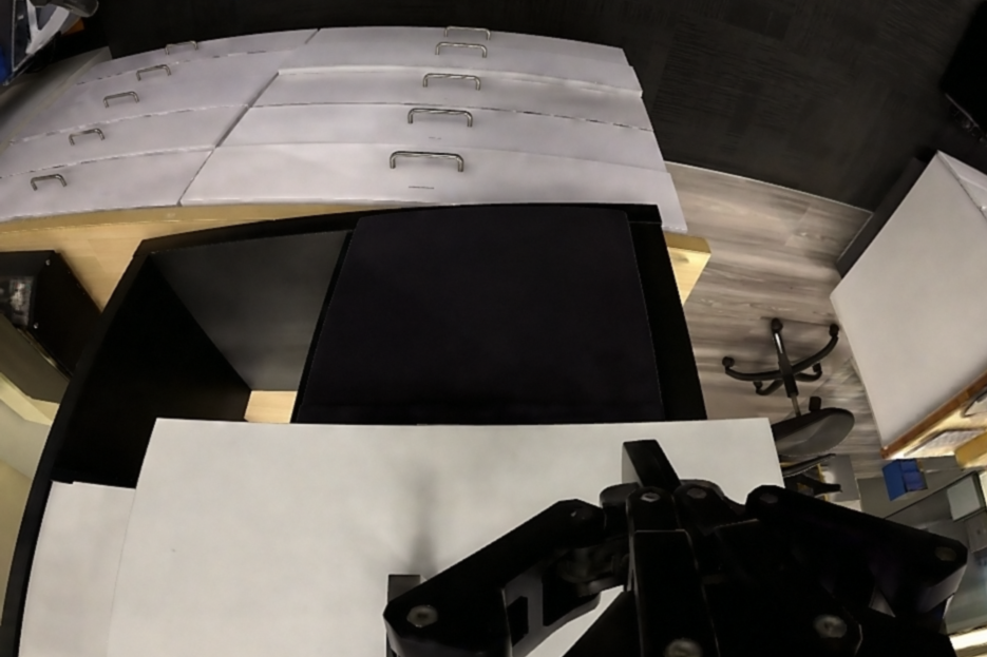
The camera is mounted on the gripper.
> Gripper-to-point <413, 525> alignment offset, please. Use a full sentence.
You point straight at point <413, 525> after moving 87 millimeters left and 41 millimeters down.
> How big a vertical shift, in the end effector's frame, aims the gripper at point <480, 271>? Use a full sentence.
In the gripper's frame, point <480, 271> sits relative to its pointing line, up or down, at 45 millimeters up.
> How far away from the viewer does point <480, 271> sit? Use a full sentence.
The distance between the camera and point <480, 271> comes out to 496 millimeters.
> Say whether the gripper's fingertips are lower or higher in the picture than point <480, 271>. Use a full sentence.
In the picture, the gripper's fingertips appear lower than point <480, 271>.
